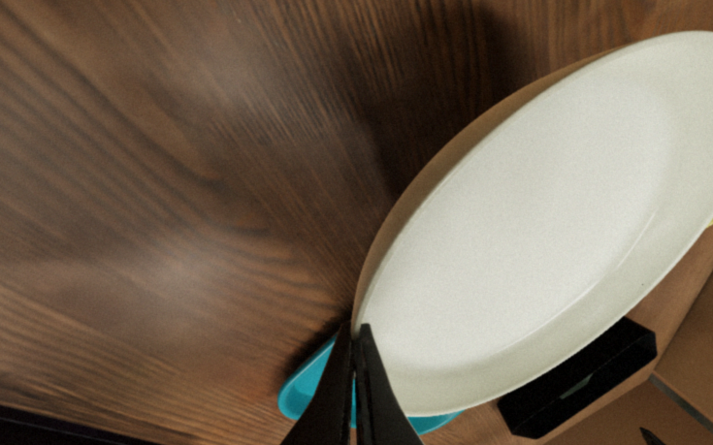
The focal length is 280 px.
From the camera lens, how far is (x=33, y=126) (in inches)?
4.41

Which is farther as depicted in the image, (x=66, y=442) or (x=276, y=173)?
(x=66, y=442)

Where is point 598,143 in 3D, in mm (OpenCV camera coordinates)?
(94, -31, 109)

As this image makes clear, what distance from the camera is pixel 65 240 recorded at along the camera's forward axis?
0.451 ft

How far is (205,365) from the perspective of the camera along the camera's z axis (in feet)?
0.70

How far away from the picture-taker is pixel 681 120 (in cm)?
11.3

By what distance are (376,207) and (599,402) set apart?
1.04 metres

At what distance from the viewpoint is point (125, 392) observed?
0.662 ft

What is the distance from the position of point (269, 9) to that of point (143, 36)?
51mm

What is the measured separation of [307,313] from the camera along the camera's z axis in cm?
22.0

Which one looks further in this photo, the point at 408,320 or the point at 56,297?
the point at 56,297

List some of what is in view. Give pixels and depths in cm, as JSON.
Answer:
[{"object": "white plate", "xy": [549, 196], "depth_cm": 11.6}]

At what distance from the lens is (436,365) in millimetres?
164

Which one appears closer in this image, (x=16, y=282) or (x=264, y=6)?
(x=264, y=6)

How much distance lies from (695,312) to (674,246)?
69.5cm

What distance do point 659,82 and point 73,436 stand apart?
1.258ft

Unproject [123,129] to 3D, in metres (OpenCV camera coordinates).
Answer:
(-0.103, -0.041, 0.122)

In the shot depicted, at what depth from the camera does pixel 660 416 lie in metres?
0.78
